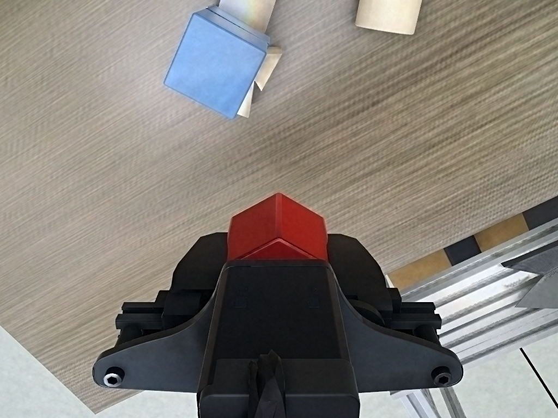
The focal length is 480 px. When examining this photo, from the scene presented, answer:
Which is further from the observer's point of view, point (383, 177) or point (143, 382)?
point (383, 177)

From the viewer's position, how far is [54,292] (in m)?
0.334

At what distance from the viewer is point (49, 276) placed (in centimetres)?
32.8

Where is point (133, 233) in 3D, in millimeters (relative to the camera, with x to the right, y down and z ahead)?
(-95, 16, 315)

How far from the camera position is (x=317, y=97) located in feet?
0.915

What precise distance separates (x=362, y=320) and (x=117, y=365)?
68 millimetres

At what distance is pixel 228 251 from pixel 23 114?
0.613 ft

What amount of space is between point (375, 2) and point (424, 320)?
0.524 feet

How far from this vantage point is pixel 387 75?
0.274 meters

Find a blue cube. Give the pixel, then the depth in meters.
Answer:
[232,61], 0.181 meters

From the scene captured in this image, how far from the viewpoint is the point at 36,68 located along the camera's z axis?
271 millimetres

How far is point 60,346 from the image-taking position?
1.160 ft

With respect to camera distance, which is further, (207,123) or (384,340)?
(207,123)

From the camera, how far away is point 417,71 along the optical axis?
0.273 metres

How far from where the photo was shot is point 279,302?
10.6 centimetres

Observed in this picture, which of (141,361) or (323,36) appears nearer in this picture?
(141,361)

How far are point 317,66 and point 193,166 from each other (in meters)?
0.096

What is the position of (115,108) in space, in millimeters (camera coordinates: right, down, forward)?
(-96, -59, 281)
